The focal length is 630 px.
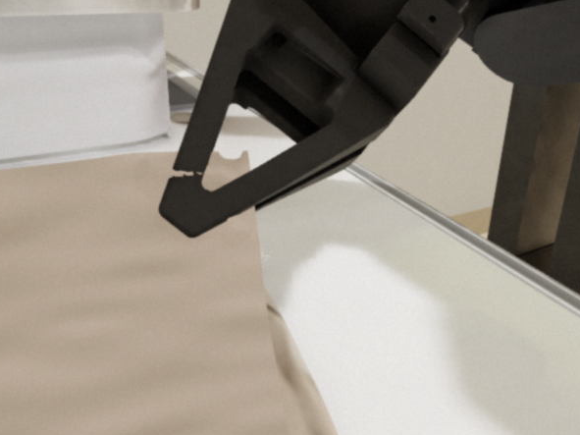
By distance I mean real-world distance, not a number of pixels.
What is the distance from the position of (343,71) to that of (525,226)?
557 millimetres

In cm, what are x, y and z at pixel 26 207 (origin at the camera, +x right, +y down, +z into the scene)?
(-8.1, -0.3, 20.8)

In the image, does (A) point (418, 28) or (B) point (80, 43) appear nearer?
(A) point (418, 28)

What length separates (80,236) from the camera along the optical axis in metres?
0.207

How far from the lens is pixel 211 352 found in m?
0.199

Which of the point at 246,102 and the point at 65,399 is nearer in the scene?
the point at 65,399

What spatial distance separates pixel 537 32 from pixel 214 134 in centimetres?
14.0

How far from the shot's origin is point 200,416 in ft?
0.620

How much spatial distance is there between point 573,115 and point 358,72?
0.543 m

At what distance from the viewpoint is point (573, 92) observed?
650mm

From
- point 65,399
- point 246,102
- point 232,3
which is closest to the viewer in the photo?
point 65,399

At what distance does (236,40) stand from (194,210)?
2.25 inches

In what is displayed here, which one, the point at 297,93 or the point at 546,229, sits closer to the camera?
the point at 297,93

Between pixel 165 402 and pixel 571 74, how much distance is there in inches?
8.06

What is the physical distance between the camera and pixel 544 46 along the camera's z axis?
0.252 metres

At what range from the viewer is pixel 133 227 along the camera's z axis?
0.209m

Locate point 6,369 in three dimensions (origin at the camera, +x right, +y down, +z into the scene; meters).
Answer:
(-0.080, 0.043, 0.191)

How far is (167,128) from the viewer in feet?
1.502

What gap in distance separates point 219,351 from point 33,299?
0.058m

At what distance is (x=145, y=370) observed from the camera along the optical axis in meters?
0.194

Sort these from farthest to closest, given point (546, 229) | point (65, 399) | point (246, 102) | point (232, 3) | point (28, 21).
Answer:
1. point (546, 229)
2. point (28, 21)
3. point (246, 102)
4. point (232, 3)
5. point (65, 399)

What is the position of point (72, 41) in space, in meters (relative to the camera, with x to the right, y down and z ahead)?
(-0.129, -0.106, 0.395)

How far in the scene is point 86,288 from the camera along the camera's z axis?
0.203 m
